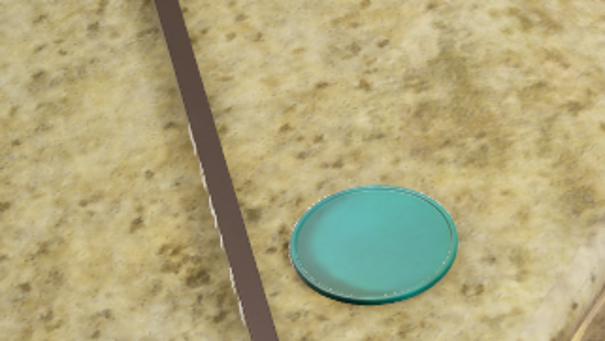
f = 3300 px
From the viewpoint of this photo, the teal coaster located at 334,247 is 1.80 m away.
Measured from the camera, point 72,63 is 1.94 m away.
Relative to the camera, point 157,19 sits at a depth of 1.96 m.
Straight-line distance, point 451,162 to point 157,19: 0.22 m.
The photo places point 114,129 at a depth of 1.89 m.
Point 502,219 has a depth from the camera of 1.82 m.
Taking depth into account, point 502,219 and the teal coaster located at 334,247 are 0.09 m apart.
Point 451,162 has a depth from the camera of 1.85 m.
